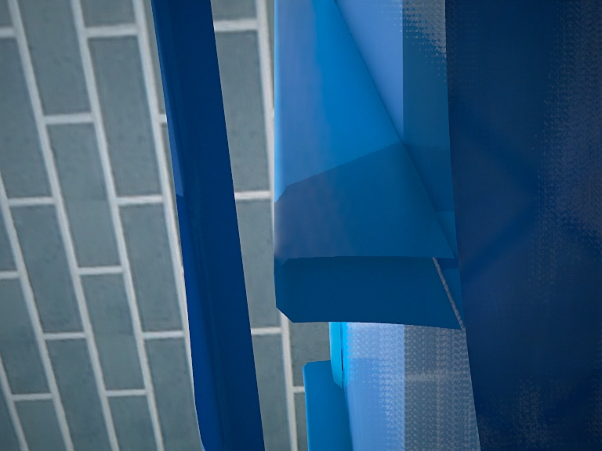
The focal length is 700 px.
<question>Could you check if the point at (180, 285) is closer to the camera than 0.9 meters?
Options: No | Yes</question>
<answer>Yes</answer>
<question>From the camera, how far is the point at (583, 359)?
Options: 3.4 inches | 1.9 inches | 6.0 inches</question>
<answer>3.4 inches</answer>
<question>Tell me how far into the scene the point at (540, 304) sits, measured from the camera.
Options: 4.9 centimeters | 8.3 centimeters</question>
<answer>8.3 centimeters</answer>
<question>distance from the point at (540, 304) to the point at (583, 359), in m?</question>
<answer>0.011 meters</answer>
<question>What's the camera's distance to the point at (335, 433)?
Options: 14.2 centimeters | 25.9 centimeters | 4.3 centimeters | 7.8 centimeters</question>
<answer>7.8 centimeters</answer>
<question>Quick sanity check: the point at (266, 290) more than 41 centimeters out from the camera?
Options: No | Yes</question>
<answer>Yes</answer>
